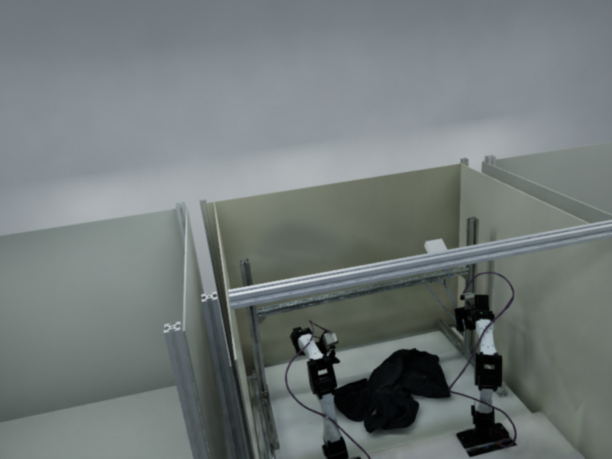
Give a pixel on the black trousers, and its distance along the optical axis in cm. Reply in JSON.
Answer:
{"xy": [395, 404], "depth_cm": 217.4}

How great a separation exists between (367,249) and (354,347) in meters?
0.56

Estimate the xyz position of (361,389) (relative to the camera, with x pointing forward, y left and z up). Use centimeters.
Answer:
(235.3, -26.0, -75.1)

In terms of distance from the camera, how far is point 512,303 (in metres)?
2.24

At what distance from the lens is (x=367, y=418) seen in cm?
216.3

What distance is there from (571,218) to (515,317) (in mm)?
631

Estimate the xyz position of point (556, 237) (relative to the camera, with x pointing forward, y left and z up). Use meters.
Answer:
(1.449, -0.726, -0.022)

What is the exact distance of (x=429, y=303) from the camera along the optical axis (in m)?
2.76

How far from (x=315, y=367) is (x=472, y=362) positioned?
1009 millimetres

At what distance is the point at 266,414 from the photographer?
7.320ft

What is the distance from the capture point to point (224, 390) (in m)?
1.39

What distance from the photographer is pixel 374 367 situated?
8.306 ft

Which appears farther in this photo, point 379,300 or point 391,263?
point 379,300

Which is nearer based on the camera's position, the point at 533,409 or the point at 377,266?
the point at 377,266

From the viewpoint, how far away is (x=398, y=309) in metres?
2.73

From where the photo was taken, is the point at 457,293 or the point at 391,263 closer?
the point at 391,263

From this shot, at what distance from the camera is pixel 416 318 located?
278.0 cm

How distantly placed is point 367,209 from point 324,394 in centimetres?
96.9
